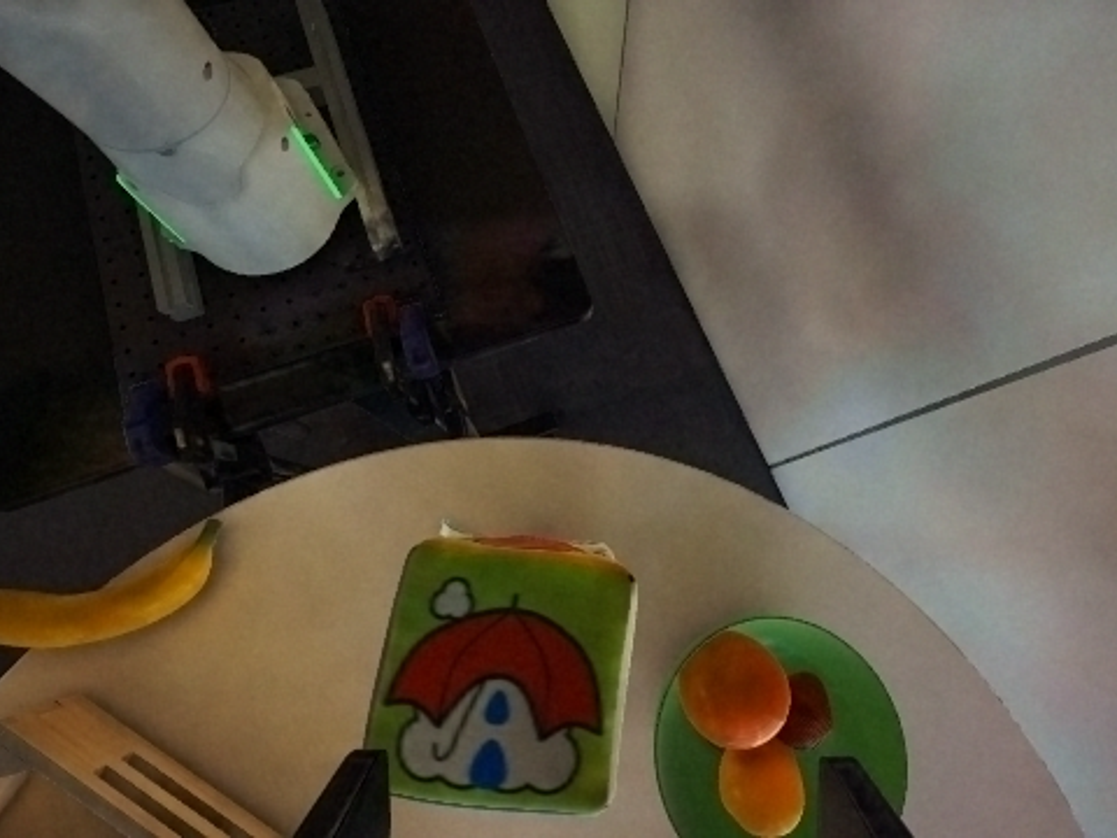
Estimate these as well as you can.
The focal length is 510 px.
- The colourful cube near (499, 722) and the yellow banana near (131, 608): which one is nearer to the camera?
= colourful cube
- Measure the width of the colourful cube near (499, 722) from the image. (in metres)
= 0.080
